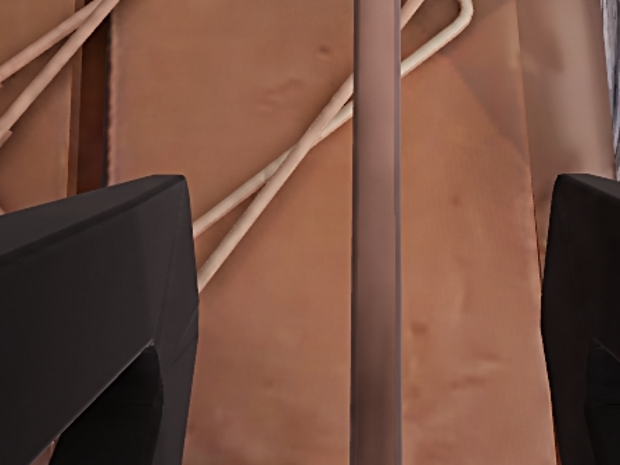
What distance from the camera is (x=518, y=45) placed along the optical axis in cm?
35.9

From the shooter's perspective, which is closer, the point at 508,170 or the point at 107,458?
the point at 107,458

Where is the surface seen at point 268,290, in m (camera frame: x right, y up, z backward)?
(-0.015, -0.021, -0.347)

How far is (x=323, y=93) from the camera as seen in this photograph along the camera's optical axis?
14.15 inches

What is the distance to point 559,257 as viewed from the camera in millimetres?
69

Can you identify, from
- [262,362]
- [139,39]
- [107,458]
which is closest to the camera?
[107,458]

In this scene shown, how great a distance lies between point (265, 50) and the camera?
364 mm

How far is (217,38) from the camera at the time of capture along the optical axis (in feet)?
1.20

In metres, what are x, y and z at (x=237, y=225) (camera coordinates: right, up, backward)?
(-0.026, 0.003, -0.342)

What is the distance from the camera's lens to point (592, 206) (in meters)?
0.06

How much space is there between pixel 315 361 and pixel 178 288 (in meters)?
0.28

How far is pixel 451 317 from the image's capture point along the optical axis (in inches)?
13.45

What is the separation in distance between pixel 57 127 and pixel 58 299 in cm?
33.3

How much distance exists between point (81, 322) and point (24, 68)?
34.3cm

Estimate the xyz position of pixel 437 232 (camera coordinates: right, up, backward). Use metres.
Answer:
(0.048, 0.000, -0.347)

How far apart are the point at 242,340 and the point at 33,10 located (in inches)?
6.19

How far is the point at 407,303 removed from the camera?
34.3 cm

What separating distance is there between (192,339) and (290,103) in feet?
0.95

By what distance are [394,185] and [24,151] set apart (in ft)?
0.96

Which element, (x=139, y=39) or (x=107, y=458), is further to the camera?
(x=139, y=39)

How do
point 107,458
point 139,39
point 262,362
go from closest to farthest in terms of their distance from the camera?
point 107,458 → point 262,362 → point 139,39

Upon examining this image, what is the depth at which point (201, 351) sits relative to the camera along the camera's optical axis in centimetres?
34.5
